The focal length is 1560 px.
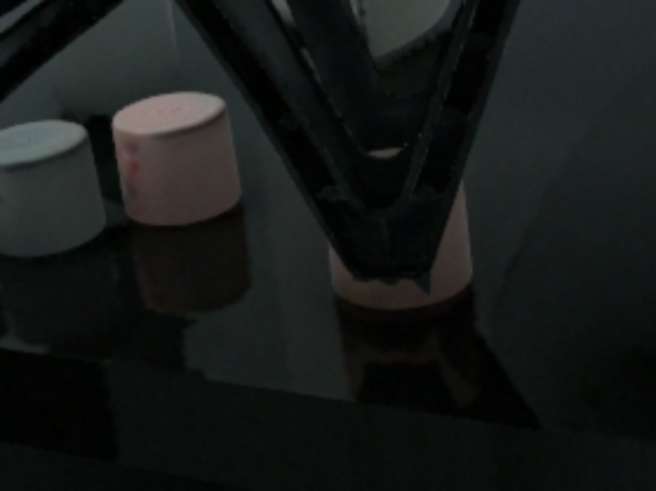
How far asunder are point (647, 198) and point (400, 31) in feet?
0.370

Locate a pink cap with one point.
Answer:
(172, 160)

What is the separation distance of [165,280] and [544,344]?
74mm

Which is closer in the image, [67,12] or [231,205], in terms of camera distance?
[231,205]

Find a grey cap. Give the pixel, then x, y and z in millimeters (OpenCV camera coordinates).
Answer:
(38, 196), at (-56, -9, 299)

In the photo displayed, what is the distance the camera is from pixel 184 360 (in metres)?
0.259

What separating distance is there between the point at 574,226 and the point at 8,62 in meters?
0.132

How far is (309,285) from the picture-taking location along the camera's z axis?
11.00 inches

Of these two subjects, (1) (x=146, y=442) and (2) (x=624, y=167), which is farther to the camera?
(2) (x=624, y=167)

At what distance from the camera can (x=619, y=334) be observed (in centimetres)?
25.1

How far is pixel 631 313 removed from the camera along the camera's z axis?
25.7 cm

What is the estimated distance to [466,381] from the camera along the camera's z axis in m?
0.243

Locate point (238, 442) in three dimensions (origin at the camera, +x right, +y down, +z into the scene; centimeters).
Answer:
(-1.5, 3.2, 25.5)

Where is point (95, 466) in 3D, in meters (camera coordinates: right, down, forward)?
(-0.050, 0.048, 0.338)

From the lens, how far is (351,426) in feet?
0.798

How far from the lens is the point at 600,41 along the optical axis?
0.385 meters

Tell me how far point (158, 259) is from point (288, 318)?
1.54 inches

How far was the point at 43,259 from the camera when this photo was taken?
30.3cm

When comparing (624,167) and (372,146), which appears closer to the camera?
(372,146)
